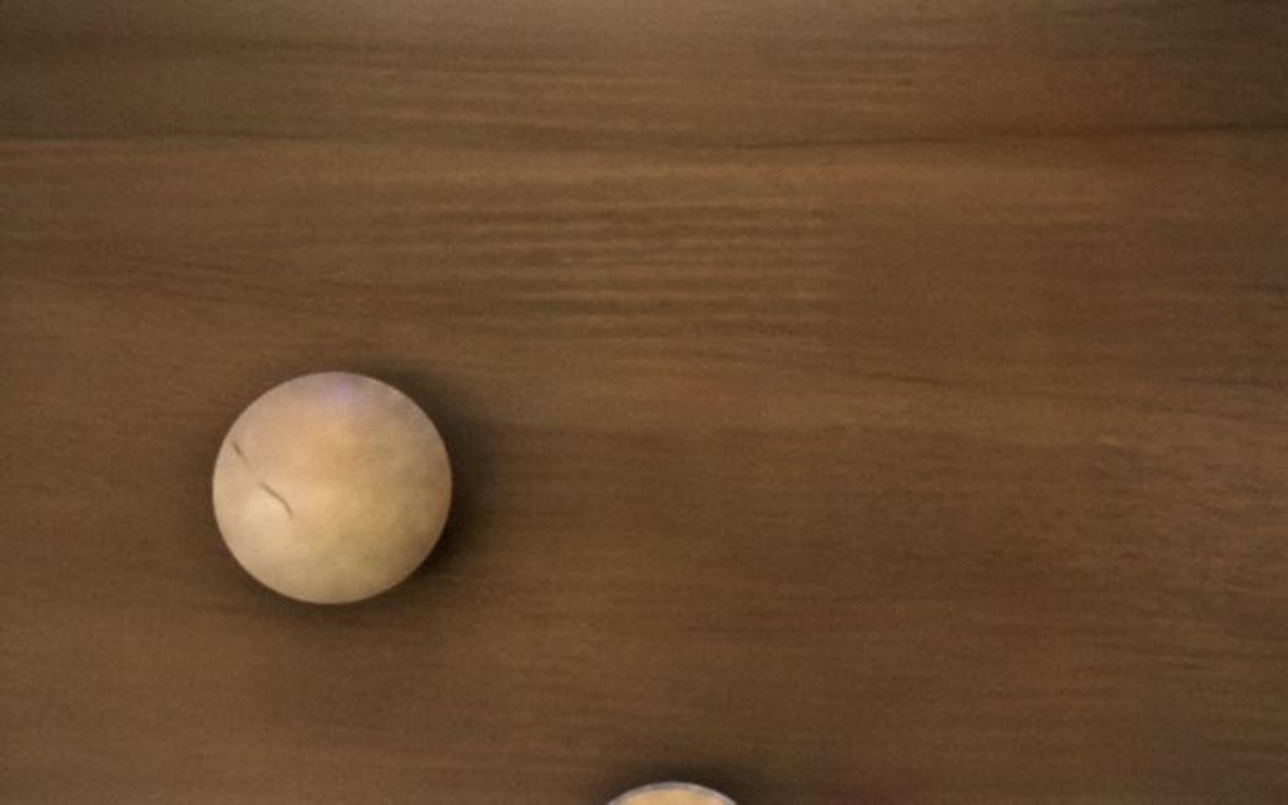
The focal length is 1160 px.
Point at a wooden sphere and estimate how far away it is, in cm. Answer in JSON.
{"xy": [346, 470], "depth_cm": 19.1}
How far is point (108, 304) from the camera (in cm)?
24.2
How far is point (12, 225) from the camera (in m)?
0.247
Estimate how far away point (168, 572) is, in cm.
22.8
